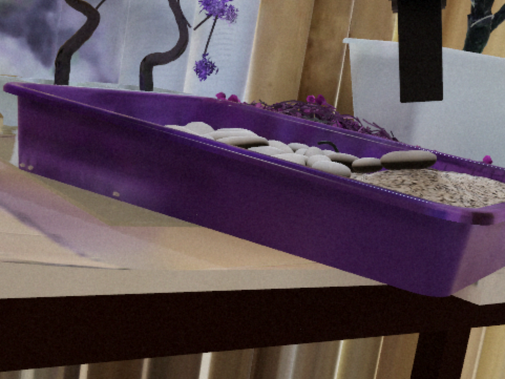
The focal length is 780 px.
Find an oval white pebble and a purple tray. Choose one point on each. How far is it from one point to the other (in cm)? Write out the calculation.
Oval white pebble: pixel (396, 162), depth ≈ 47.0 cm
Purple tray: pixel (96, 123), depth ≈ 43.5 cm
Gap in the image plane ≈ 17.6 cm
Depth gap = 47.0 - 43.5 = 3.5 cm
Total distance = sqrt(gap in the image plane^2 + depth gap^2) = sqrt(17.6^2 + 3.5^2) = 17.9 cm
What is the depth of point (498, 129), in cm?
82.4
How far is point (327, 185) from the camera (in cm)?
33.9
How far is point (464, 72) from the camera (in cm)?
77.3
